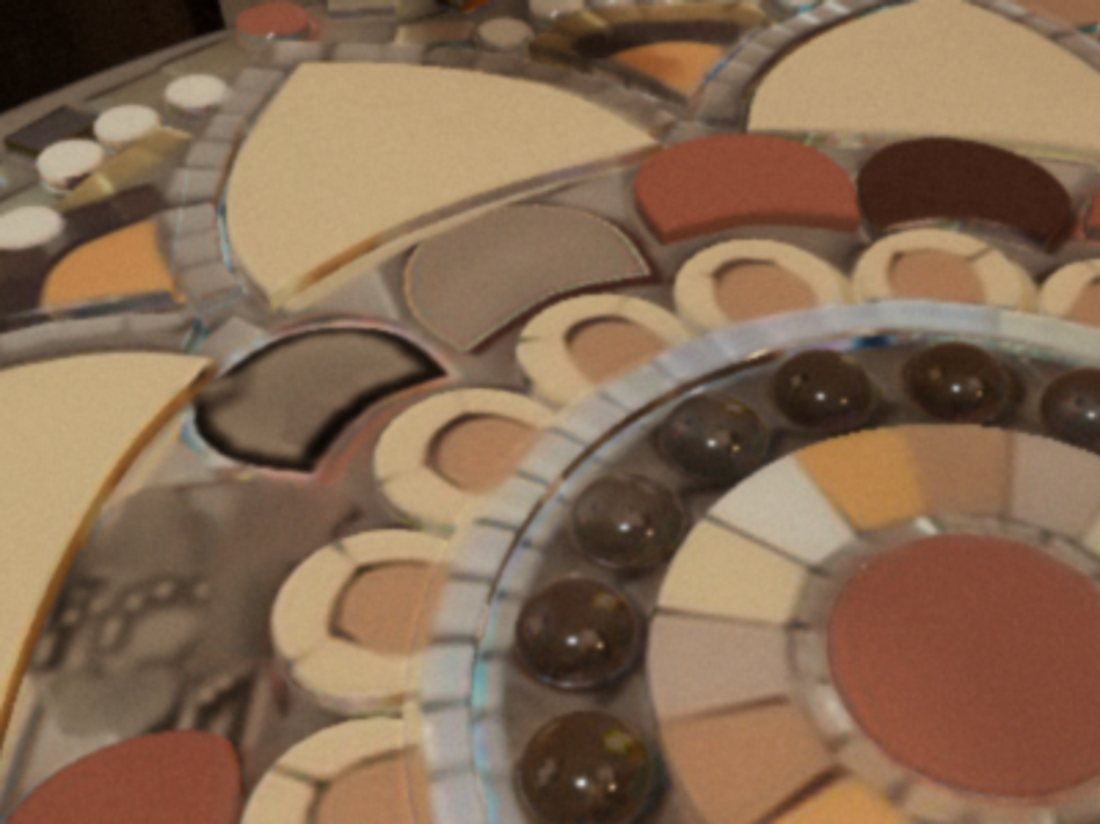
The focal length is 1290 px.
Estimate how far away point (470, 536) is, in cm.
20.4
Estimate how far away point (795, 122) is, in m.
0.289
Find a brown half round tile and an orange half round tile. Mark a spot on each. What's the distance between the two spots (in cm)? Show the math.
Brown half round tile: pixel (966, 188), depth ≈ 27.5 cm
Orange half round tile: pixel (696, 186), depth ≈ 27.1 cm
Gap in the image plane ≈ 5.8 cm
Depth gap = 27.5 - 27.1 = 0.4 cm
Straight-line distance = √(gap in the image plane² + depth gap²) = √(5.8² + 0.4²) = 5.8 cm
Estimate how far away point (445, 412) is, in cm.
22.3
